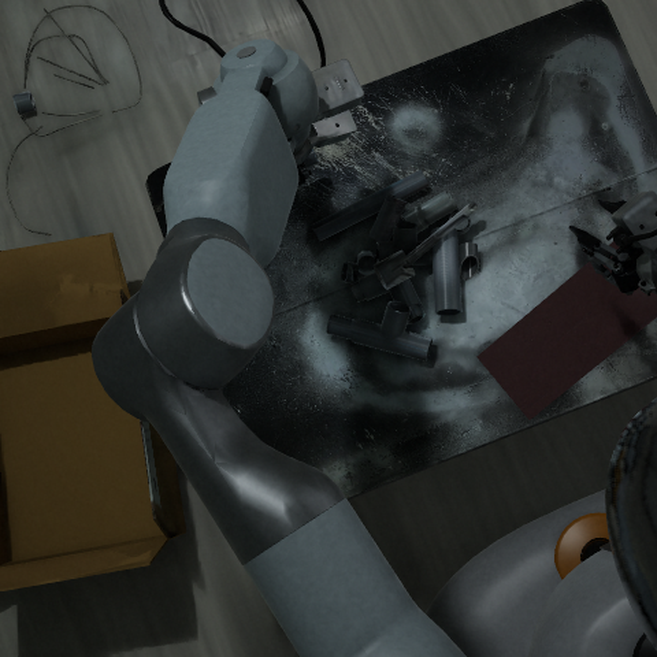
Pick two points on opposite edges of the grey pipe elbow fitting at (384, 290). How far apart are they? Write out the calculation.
Actual size ≈ 7.6 cm
Opposite edges: (358, 280), (420, 305)
Apparent size = sqrt((420 - 358)^2 + (305 - 280)^2) = 67 px
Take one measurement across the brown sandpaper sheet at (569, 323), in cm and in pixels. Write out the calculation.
Actual size ≈ 9.8 cm
Opposite edges: (547, 295), (601, 362)
Apparent size = sqrt((601 - 547)^2 + (362 - 295)^2) = 86 px
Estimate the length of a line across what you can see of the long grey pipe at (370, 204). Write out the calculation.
Actual size ≈ 14.4 cm
Opposite edges: (314, 233), (425, 177)
Apparent size = sqrt((425 - 314)^2 + (233 - 177)^2) = 124 px
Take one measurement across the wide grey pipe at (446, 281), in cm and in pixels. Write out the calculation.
Actual size ≈ 9.0 cm
Opposite edges: (444, 237), (448, 315)
Apparent size = sqrt((448 - 444)^2 + (315 - 237)^2) = 78 px
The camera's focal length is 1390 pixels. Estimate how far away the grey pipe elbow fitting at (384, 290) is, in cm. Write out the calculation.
Distance from the camera = focal length * actual size / apparent size = 1390 * 7.6 / 67 = 157.7 cm
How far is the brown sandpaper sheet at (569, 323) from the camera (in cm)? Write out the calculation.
Distance from the camera = focal length * actual size / apparent size = 1390 * 9.8 / 86 = 158.4 cm
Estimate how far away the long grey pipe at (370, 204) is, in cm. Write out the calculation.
Distance from the camera = focal length * actual size / apparent size = 1390 * 14.4 / 124 = 161.4 cm
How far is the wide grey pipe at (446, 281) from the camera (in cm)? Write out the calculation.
Distance from the camera = focal length * actual size / apparent size = 1390 * 9.0 / 78 = 160.4 cm
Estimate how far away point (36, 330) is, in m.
1.798
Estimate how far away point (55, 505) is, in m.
1.818
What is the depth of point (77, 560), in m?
1.681
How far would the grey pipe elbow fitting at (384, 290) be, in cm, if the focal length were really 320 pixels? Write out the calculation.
Distance from the camera = focal length * actual size / apparent size = 320 * 7.6 / 67 = 36.3 cm
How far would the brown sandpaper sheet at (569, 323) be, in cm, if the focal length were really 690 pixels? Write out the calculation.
Distance from the camera = focal length * actual size / apparent size = 690 * 9.8 / 86 = 78.6 cm
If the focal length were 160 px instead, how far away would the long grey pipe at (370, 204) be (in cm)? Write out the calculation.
Distance from the camera = focal length * actual size / apparent size = 160 * 14.4 / 124 = 18.6 cm
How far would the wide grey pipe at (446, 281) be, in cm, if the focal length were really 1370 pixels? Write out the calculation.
Distance from the camera = focal length * actual size / apparent size = 1370 * 9.0 / 78 = 158.1 cm
